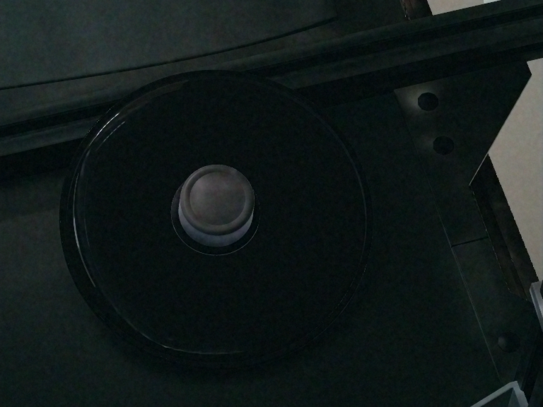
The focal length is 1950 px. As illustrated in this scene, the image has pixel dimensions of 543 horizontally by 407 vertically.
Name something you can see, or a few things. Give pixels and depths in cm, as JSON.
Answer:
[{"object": "dark round disc", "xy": [212, 248], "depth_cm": 72.2}]

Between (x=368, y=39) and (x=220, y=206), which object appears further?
(x=368, y=39)

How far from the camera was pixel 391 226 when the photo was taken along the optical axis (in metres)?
0.752

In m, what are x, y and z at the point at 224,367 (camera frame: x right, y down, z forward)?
(-0.017, 0.060, 0.716)

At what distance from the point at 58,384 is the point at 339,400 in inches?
4.09

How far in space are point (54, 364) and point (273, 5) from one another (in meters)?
0.181

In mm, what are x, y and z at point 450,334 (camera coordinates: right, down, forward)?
(67, 49, 729)

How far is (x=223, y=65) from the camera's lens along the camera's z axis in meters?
0.763

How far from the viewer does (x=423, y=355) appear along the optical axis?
72.5 centimetres

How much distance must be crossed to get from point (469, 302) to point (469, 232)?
0.095ft

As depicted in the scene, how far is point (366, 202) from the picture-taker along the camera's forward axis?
73.9cm

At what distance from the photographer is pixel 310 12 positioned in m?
0.798

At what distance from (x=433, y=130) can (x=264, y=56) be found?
2.86 inches

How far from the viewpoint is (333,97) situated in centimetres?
77.2

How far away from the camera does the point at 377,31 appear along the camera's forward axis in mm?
772

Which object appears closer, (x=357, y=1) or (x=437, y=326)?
(x=437, y=326)

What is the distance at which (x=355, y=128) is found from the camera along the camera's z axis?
0.773 m
